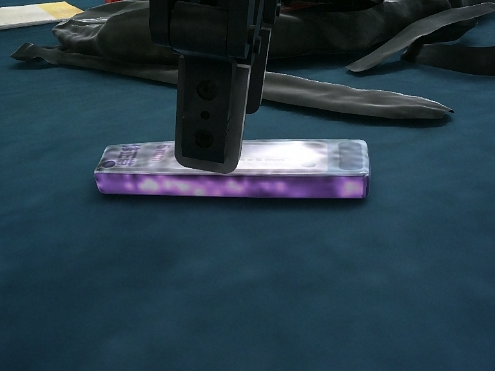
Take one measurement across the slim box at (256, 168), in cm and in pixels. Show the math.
True size: about 10.9 cm
Edges: (95, 168), (370, 168)
Apparent size = 370 - 95 = 275 px
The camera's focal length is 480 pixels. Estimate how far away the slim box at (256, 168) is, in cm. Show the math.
Depth = focal length * true size / apparent size = 480 * 10.9 / 275 = 19.0 cm
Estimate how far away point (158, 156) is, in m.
0.202
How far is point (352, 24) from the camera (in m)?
0.348
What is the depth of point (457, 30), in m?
0.384
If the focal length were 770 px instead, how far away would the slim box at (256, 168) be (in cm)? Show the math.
Depth = focal length * true size / apparent size = 770 * 10.9 / 275 = 30.5 cm
